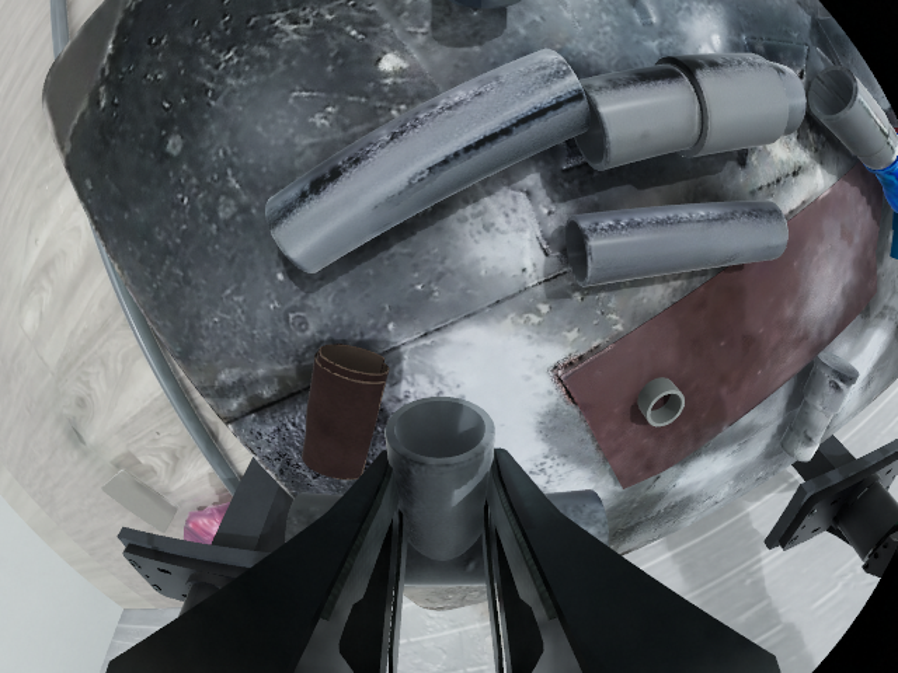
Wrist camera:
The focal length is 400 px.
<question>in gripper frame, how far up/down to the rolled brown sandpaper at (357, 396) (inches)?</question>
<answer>0.7 inches down.</answer>
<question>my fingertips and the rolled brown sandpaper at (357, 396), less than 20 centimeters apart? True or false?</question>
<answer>True.</answer>
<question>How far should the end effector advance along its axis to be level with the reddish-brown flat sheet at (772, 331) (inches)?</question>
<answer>~3.0 inches.</answer>
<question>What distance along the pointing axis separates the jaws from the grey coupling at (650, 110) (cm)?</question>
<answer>~4.5 centimeters.</answer>
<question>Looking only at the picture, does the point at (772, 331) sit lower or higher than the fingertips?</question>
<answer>Higher.</answer>
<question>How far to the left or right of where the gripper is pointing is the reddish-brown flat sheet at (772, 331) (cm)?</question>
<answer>17.8 centimeters to the right.</answer>
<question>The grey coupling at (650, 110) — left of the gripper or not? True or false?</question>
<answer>False.</answer>
